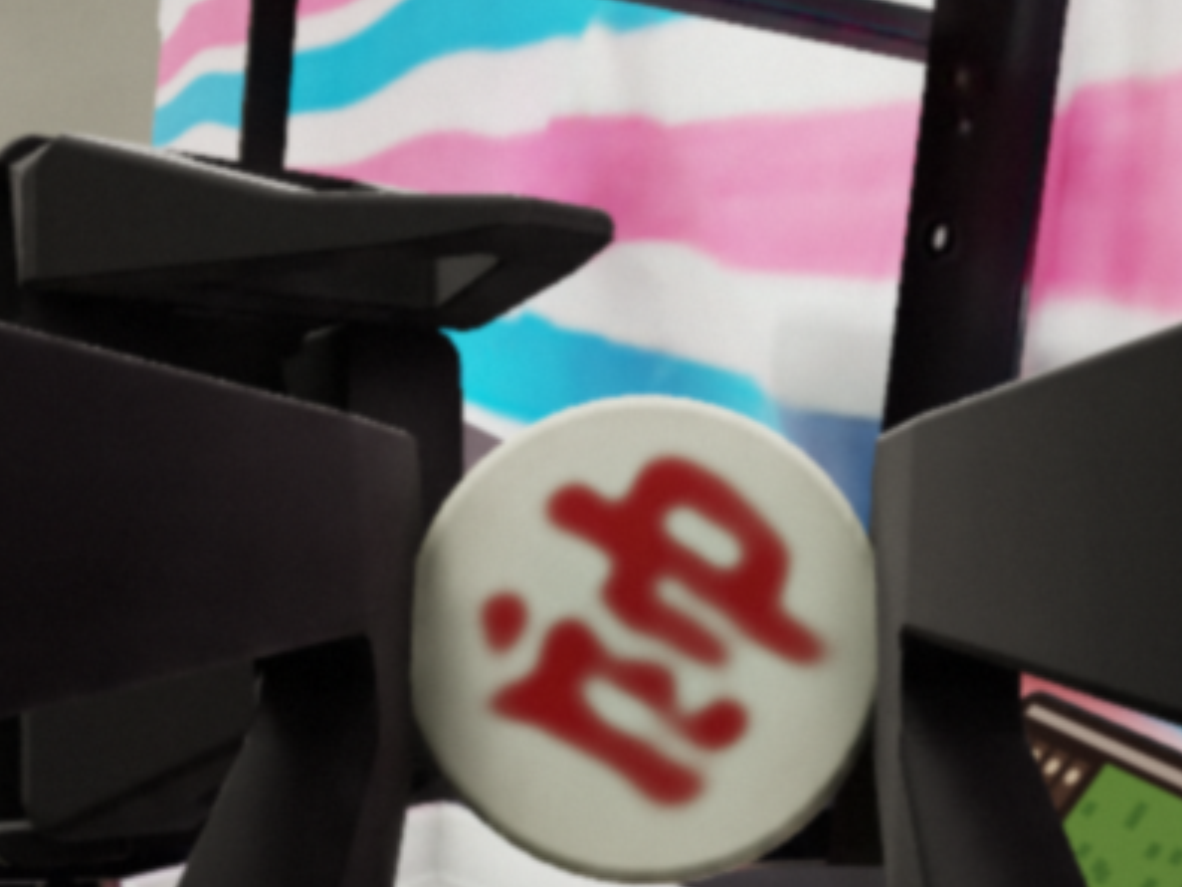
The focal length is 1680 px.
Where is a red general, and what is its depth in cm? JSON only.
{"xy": [652, 598], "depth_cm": 9.0}
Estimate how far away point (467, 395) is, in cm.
123.6
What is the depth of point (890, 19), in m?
0.580
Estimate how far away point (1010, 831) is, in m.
0.075
